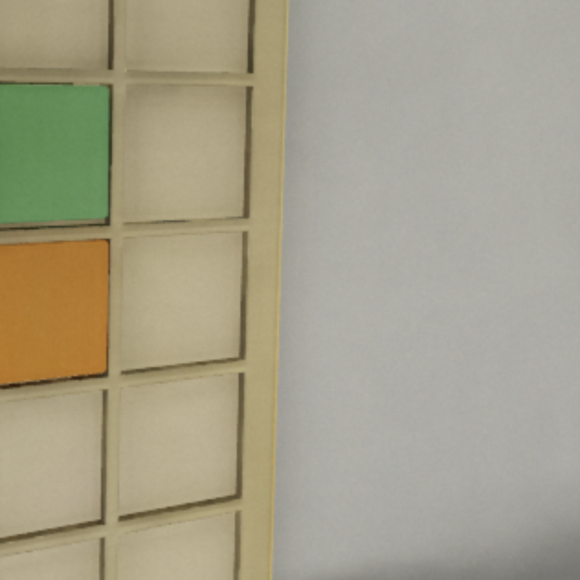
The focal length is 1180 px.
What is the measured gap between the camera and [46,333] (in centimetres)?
22.1

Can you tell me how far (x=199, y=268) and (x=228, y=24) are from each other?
1.93 inches

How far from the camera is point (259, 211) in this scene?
240mm

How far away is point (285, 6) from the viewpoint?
23.4cm

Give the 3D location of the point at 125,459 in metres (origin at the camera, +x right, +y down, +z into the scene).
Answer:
(-0.032, 0.033, 0.239)

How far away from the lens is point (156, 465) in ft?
0.794

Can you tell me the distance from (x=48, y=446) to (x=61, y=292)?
31 mm

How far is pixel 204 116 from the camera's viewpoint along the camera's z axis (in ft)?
0.764

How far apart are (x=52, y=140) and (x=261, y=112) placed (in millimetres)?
43

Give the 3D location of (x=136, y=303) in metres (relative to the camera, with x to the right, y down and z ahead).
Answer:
(-0.030, 0.002, 0.234)

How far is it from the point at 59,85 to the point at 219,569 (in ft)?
0.348

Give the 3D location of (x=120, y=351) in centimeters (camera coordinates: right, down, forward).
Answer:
(-3.2, 1.1, 23.1)

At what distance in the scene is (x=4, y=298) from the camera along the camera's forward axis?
0.216 metres

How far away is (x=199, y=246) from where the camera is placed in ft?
0.780

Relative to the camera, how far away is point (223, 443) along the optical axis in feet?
0.815

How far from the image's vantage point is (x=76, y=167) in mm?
218
